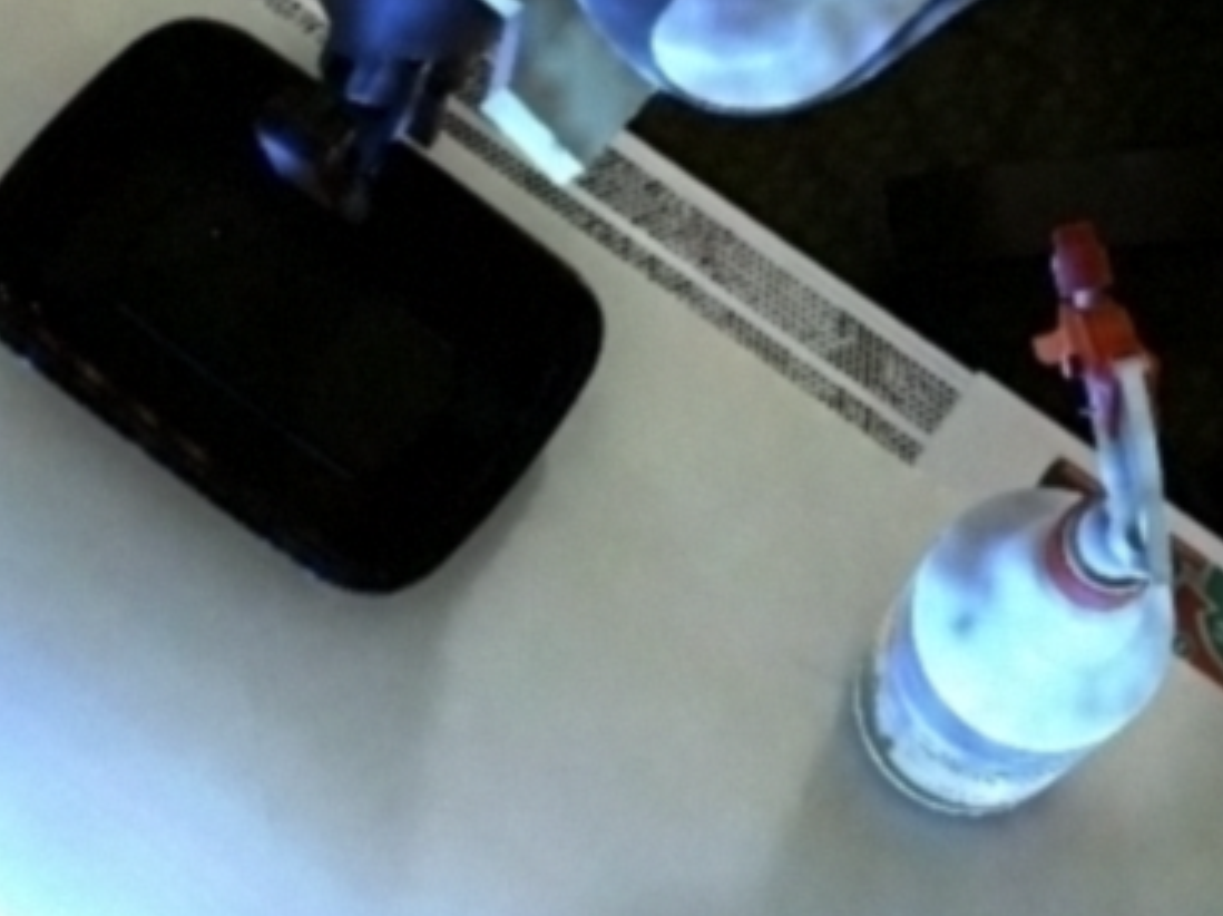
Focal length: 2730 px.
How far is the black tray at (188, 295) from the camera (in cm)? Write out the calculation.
True span: about 22.6 cm
Opposite edges: (46, 126), (519, 481)
Span in the image = sqrt((519 - 46)^2 + (481 - 126)^2) = 591 px
Distance from the camera = focal length * true span / span in the image = 2730 * 22.6 / 591 = 104.4 cm
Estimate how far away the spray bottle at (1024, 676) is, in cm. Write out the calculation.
True span: about 8.1 cm
Opposite edges: (921, 565), (1092, 750)
Span in the image = sqrt((1092 - 921)^2 + (750 - 565)^2) = 252 px
Distance from the camera = focal length * true span / span in the image = 2730 * 8.1 / 252 = 87.8 cm
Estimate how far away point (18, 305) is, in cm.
103.1
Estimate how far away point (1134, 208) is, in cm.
188.3
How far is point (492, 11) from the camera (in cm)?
91.9
